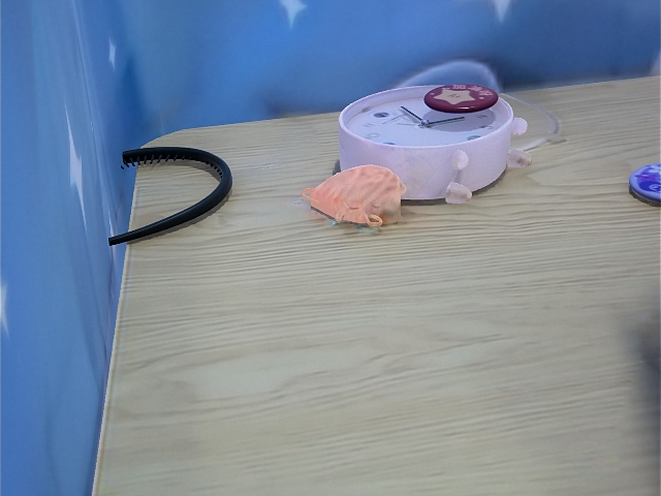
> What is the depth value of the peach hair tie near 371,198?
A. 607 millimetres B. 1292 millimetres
A
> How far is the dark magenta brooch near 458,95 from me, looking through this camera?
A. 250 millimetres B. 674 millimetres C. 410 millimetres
B
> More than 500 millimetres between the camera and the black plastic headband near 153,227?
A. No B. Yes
B
